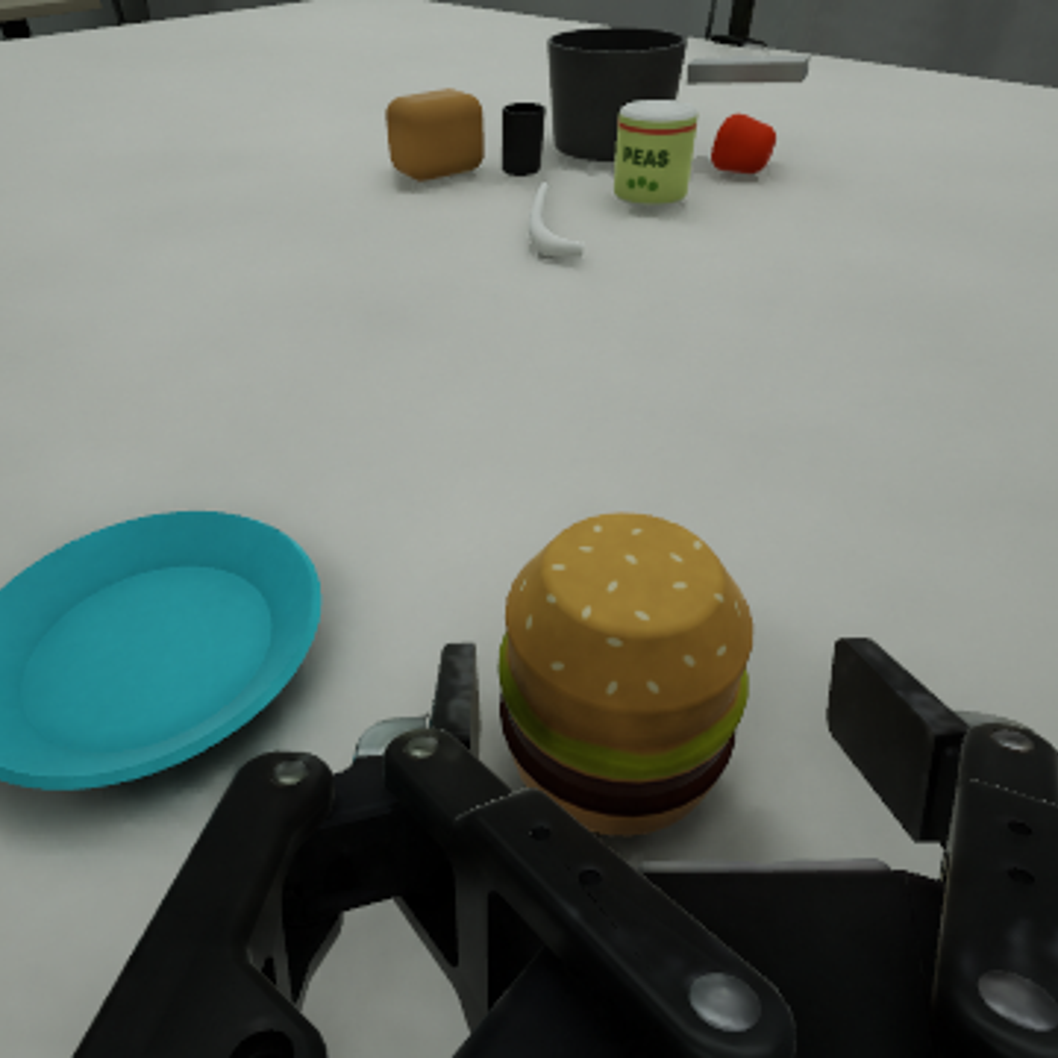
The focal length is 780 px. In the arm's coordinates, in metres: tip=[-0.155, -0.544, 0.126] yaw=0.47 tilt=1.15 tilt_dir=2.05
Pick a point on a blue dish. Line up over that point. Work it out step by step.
Blue dish: pixel (42, 703)
Going straight down, the gripper lands at: (633, 745)
Error right in the image ≈ -0.150 m
Error up in the image ≈ 0.013 m
Image right, in the arm's axes = (cos(yaw), sin(yaw)) = (cos(0.47), sin(0.47)) = (0.892, 0.453)
Image up, in the arm's axes = (-sin(yaw), cos(yaw)) = (-0.453, 0.892)
Move = error right * image right + error up * image up = -0.150 * (0.892, 0.453) + 0.013 * (-0.453, 0.892) = (-0.140, -0.056) m
Goal = tip + move = (-0.155, -0.544) + (-0.140, -0.056) = (-0.295, -0.600) m
Distance to move = sqrt((-0.140)^2 + (-0.056)^2) = 0.151 m
Lined up already (within 0.02 m)? 0.151 >= 0.02, so no
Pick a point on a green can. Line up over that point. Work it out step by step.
Green can: pixel (656, 171)
Going straight down, the gripper lands at: (633, 745)
Error right in the image ≈ 0.064 m
Error up in the image ≈ 0.379 m
Image right, in the arm's axes = (cos(yaw), sin(yaw)) = (cos(0.47), sin(0.47)) = (0.892, 0.453)
Image up, in the arm's axes = (-sin(yaw), cos(yaw)) = (-0.453, 0.892)
Move = error right * image right + error up * image up = 0.064 * (0.892, 0.453) + 0.379 * (-0.453, 0.892) = (-0.115, 0.367) m
Goal = tip + move = (-0.155, -0.544) + (-0.115, 0.367) = (-0.270, -0.177) m
Distance to move = sqrt((-0.115)^2 + 0.367^2) = 0.385 m
Lined up already (within 0.02 m)? 0.385 >= 0.02, so no
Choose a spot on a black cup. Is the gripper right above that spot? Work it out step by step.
Black cup: pixel (521, 127)
Going straight down, the gripper lands at: (633, 745)
Error right in the image ≈ -0.014 m
Error up in the image ≈ 0.448 m
Image right, in the arm's axes = (cos(yaw), sin(yaw)) = (cos(0.47), sin(0.47)) = (0.892, 0.453)
Image up, in the arm's axes = (-sin(yaw), cos(yaw)) = (-0.453, 0.892)
Move = error right * image right + error up * image up = -0.014 * (0.892, 0.453) + 0.448 * (-0.453, 0.892) = (-0.215, 0.393) m
Goal = tip + move = (-0.155, -0.544) + (-0.215, 0.393) = (-0.370, -0.151) m
Distance to move = sqrt((-0.215)^2 + 0.393^2) = 0.448 m
Lined up (within 0.02 m)? 0.448 >= 0.02, so no
